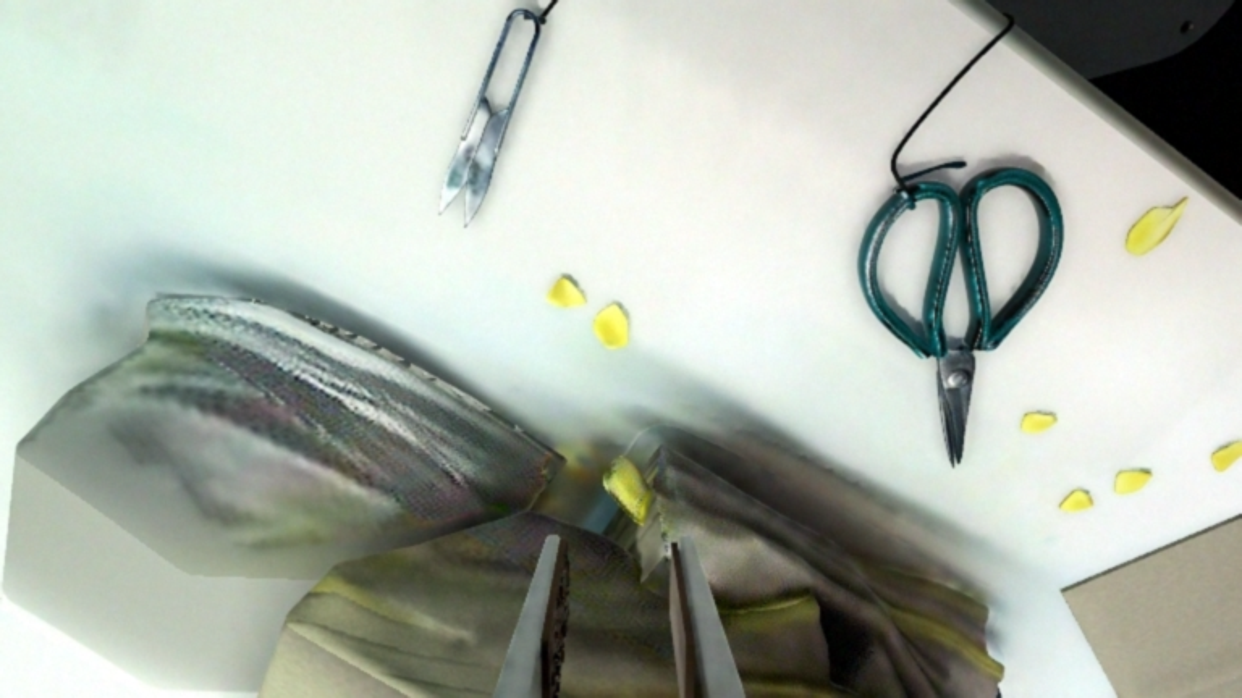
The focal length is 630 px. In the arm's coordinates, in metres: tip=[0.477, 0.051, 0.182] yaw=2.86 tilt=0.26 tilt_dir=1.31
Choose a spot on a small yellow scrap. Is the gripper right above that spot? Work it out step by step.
Small yellow scrap: pixel (1160, 217)
Spot straight below the gripper: (618, 338)
Error right in the image ≈ 0.274 m
Error up in the image ≈ 0.066 m
Image right, in the arm's axes = (cos(yaw), sin(yaw)) = (cos(2.86), sin(2.86)) = (-0.961, 0.278)
Image up, in the arm's axes = (-sin(yaw), cos(yaw)) = (-0.278, -0.961)
Move = error right × image right + error up × image up = 0.274 × (-0.961, 0.278) + 0.066 × (-0.278, -0.961) = (-0.282, 0.013) m
Target = tip + move = (0.477, 0.051) + (-0.282, 0.013) = (0.195, 0.064) m
Length of the move = √((-0.282)² + 0.013²) = 0.282 m
Lined up (within 0.02 m)? 0.282 ≥ 0.02, so no
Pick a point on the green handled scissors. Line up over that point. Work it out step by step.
Green handled scissors: pixel (1050, 220)
Spot straight below the gripper: (618, 338)
Error right in the image ≈ 0.212 m
Error up in the image ≈ 0.067 m
Image right, in the arm's axes = (cos(yaw), sin(yaw)) = (cos(2.86), sin(2.86)) = (-0.961, 0.278)
Image up, in the arm's axes = (-sin(yaw), cos(yaw)) = (-0.278, -0.961)
Move = error right × image right + error up × image up = 0.212 × (-0.961, 0.278) + 0.067 × (-0.278, -0.961) = (-0.222, -0.005) m
Target = tip + move = (0.477, 0.051) + (-0.222, -0.005) = (0.255, 0.046) m
Length of the move = √((-0.222)² + (-0.005)²) = 0.222 m
Lined up before moving (within 0.02 m)? 0.222 ≥ 0.02, so no
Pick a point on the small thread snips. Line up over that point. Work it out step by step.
Small thread snips: pixel (479, 155)
Spot straight below the gripper: (618, 338)
Error right in the image ≈ -0.065 m
Error up in the image ≈ 0.098 m
Image right, in the arm's axes = (cos(yaw), sin(yaw)) = (cos(2.86), sin(2.86)) = (-0.961, 0.278)
Image up, in the arm's axes = (-sin(yaw), cos(yaw)) = (-0.278, -0.961)
Move = error right × image right + error up × image up = -0.065 × (-0.961, 0.278) + 0.098 × (-0.278, -0.961) = (0.035, -0.112) m
Target = tip + move = (0.477, 0.051) + (0.035, -0.112) = (0.512, -0.061) m
Length of the move = √(0.035² + (-0.112)²) = 0.117 m
Lined up before moving (within 0.02 m)? 0.117 ≥ 0.02, so no
